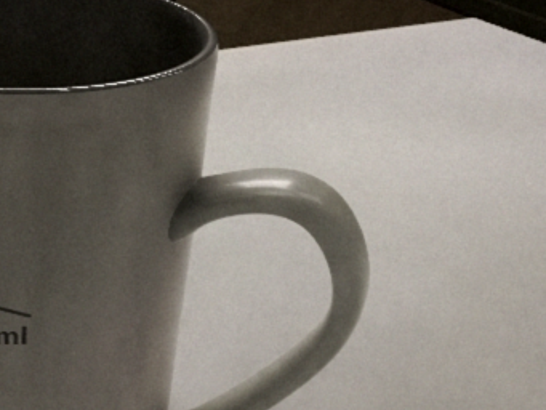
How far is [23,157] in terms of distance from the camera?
19.2 cm

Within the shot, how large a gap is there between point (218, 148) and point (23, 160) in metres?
0.32

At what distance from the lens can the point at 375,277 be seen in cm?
41.1

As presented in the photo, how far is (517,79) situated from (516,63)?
0.108 ft

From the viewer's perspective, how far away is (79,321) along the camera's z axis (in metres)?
0.21

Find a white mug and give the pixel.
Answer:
(55, 156)

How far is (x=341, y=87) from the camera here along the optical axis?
0.61 metres

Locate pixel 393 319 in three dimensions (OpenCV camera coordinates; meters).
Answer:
(0.042, 0.040, 0.384)

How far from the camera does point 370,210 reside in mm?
465

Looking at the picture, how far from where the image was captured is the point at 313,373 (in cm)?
23.0

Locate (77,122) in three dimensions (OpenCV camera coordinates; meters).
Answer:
(-0.035, -0.015, 0.193)

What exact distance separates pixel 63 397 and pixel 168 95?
2.63 inches

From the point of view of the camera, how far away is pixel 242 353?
1.162ft

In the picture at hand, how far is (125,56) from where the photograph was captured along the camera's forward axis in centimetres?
26.0
